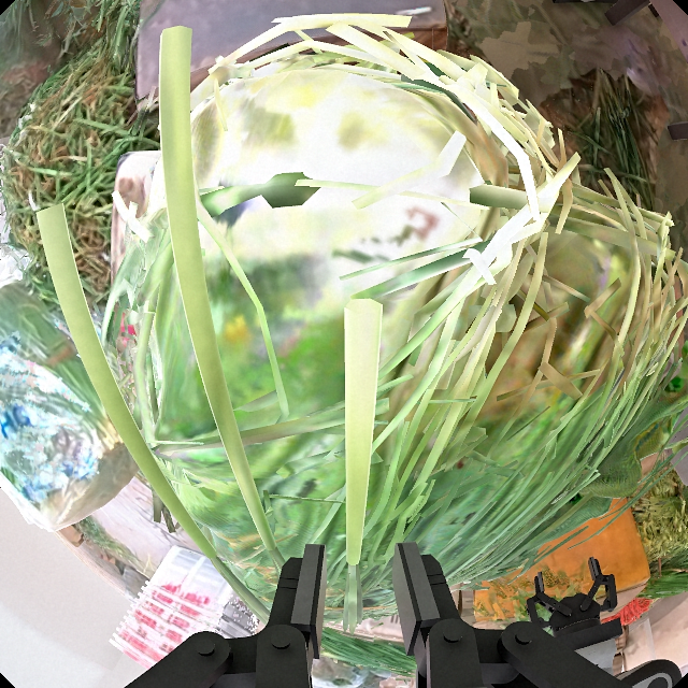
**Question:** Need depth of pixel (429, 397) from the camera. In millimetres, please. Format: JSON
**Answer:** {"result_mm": 88}

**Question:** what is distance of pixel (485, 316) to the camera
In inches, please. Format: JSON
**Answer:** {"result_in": 3}

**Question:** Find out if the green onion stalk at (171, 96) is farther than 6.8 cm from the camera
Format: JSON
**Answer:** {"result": false}

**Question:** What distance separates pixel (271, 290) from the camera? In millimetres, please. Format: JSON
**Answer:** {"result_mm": 74}

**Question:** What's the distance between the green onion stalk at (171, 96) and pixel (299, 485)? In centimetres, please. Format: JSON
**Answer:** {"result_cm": 12}

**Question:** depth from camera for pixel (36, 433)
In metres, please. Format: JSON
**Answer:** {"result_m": 0.42}

